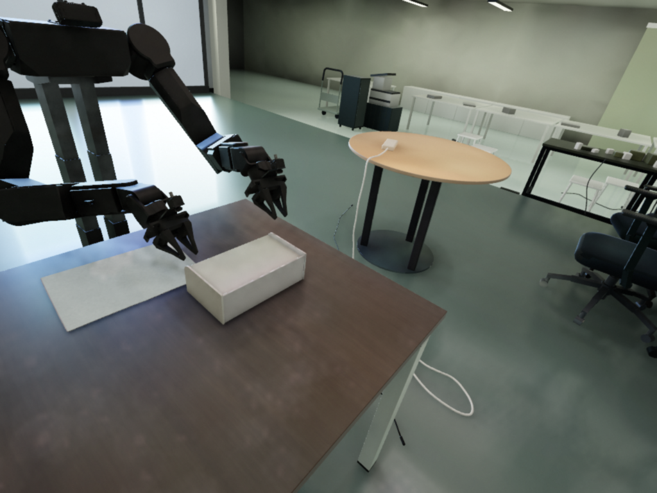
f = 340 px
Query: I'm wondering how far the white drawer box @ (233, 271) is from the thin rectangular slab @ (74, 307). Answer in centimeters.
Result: 32.8
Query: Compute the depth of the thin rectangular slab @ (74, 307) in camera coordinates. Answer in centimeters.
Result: 70.2
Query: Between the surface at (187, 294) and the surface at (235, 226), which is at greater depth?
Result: surface at (235, 226)
